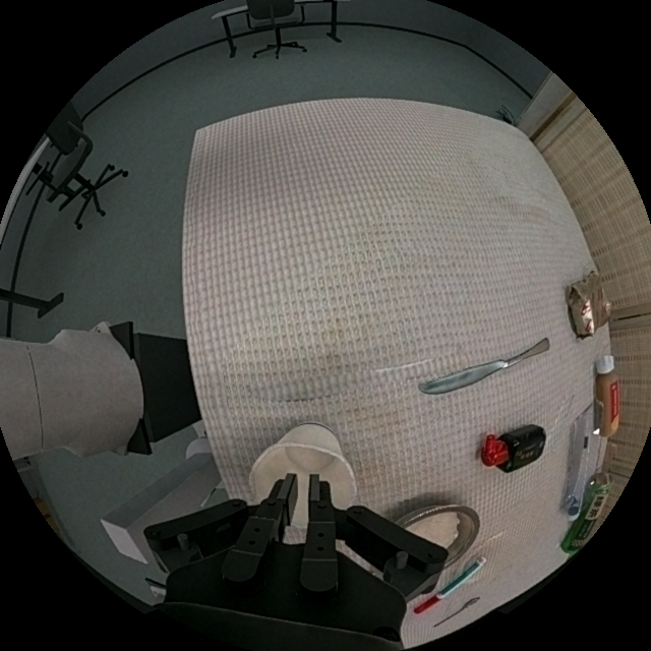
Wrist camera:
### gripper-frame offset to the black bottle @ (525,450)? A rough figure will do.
25 cm right / 3 cm down / 5 cm forward

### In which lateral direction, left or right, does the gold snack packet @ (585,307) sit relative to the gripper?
right

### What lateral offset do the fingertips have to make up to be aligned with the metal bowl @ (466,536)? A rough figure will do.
19 cm right

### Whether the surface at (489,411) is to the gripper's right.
yes

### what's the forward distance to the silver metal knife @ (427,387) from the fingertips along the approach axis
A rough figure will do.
8 cm

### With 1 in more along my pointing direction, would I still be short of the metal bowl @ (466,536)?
yes

